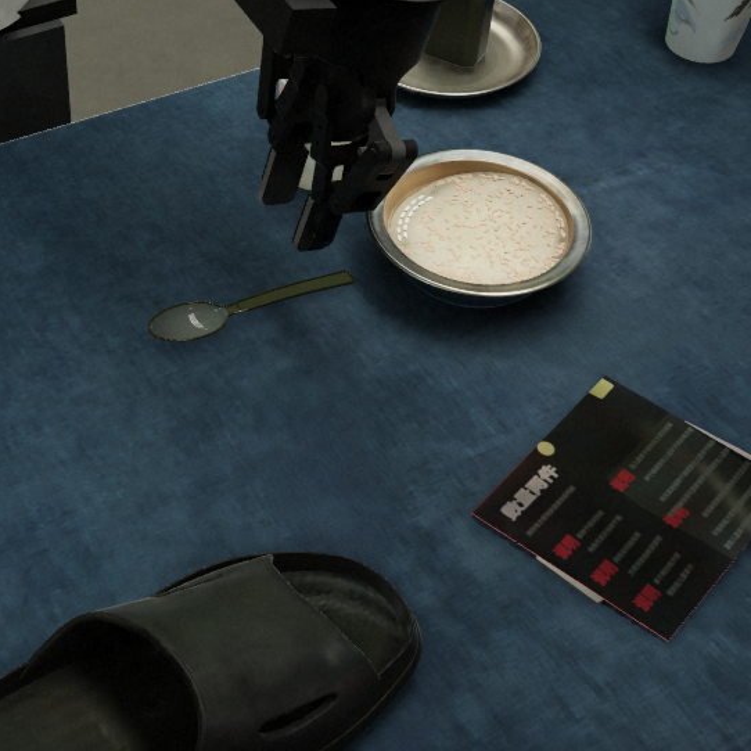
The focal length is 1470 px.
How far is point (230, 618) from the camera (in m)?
0.676
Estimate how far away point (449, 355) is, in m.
0.868
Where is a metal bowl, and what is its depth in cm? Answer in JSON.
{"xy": [426, 168], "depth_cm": 93.3}
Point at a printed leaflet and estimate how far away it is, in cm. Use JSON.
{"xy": [618, 521], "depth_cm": 78.0}
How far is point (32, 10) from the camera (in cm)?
109.4
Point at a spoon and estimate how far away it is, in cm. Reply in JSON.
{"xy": [207, 320], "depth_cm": 88.4}
